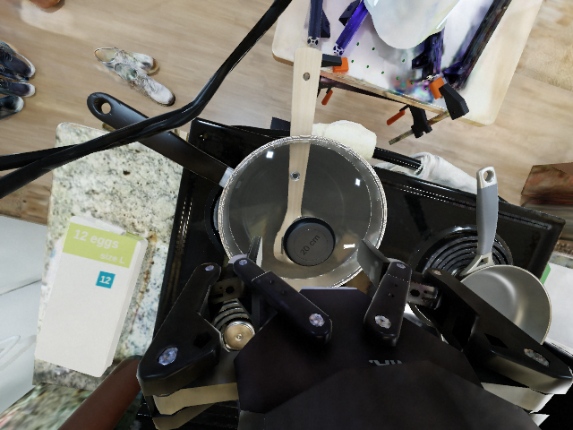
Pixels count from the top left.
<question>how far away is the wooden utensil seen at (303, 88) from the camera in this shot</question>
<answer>roughly 18.4cm</answer>
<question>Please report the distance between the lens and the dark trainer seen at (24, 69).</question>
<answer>roughly 103.3cm</answer>
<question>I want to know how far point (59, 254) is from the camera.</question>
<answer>roughly 38.2cm</answer>
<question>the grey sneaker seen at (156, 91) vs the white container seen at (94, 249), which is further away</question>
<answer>the grey sneaker</answer>
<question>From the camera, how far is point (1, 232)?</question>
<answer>roughly 98.7cm</answer>
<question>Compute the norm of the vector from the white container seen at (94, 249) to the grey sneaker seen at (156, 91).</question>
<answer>roughly 117.9cm</answer>
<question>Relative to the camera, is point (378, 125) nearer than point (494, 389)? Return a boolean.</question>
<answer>false</answer>
